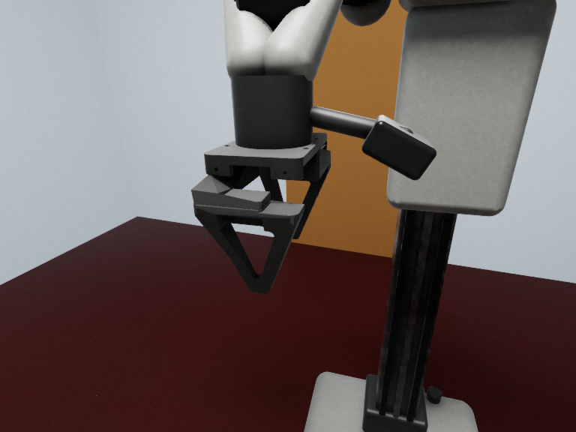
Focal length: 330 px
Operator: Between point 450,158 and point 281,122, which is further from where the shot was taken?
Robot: Point 450,158.
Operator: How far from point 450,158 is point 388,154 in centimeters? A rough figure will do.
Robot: 31 centimeters.
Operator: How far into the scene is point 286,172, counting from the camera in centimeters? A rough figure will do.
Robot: 20 centimeters.
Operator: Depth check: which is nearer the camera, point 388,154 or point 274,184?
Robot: Point 388,154.
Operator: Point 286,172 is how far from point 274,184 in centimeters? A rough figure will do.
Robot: 11 centimeters.
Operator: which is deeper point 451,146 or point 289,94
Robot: Point 451,146.
